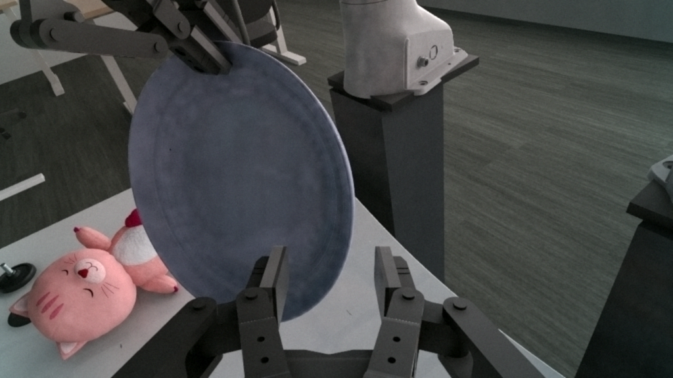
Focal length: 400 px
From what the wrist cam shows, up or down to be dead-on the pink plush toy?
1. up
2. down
2
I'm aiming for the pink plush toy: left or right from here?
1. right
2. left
2
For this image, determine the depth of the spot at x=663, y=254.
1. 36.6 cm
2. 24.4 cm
1
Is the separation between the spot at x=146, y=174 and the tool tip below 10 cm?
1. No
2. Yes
1
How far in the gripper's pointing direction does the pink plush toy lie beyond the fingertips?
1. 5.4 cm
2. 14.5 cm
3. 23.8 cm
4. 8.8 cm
3
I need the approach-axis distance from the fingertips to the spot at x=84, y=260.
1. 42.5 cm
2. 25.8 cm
2
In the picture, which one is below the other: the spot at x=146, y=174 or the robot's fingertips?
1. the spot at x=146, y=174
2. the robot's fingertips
2
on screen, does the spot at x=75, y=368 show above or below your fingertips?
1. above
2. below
2
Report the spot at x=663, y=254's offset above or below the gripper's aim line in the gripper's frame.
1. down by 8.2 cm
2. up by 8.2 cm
1
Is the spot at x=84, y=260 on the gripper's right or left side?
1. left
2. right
1
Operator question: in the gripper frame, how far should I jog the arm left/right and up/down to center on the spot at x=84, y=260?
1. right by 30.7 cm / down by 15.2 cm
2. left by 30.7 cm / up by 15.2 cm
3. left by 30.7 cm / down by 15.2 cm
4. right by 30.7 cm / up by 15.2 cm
3
